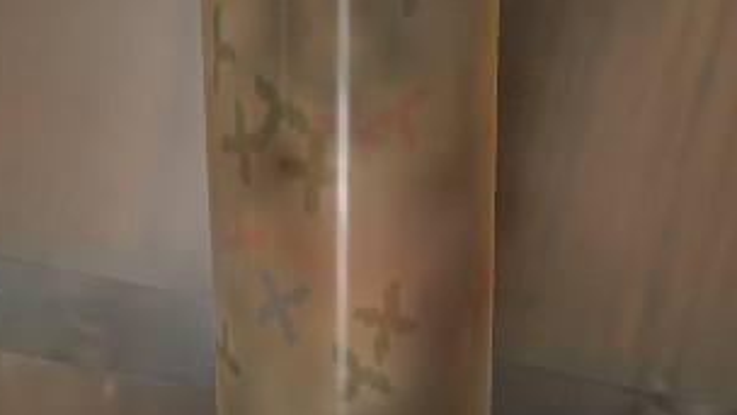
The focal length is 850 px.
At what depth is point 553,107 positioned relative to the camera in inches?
4.89

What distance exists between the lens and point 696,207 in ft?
0.417

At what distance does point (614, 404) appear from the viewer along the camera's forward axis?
5.23 inches

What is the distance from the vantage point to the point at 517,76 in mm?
123

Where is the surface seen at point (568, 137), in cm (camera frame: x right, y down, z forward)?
(3.0, -1.0, 12.5)

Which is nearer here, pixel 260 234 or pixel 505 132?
pixel 260 234

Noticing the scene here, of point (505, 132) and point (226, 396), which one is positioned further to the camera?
point (505, 132)

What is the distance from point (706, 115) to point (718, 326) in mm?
33

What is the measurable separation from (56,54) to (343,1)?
0.200 ft

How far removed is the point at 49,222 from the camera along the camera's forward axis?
4.98 inches

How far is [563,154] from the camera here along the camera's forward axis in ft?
0.411

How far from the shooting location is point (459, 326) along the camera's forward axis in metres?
0.089

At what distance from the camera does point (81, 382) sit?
131 mm

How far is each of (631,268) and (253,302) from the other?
0.067m

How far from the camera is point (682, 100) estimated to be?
12.4 cm

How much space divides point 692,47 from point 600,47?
1.4 centimetres

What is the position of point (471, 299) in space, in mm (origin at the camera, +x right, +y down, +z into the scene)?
(11, 10, 90)

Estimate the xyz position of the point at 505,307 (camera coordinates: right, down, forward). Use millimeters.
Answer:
(21, 15, 130)

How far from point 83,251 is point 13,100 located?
0.024 metres
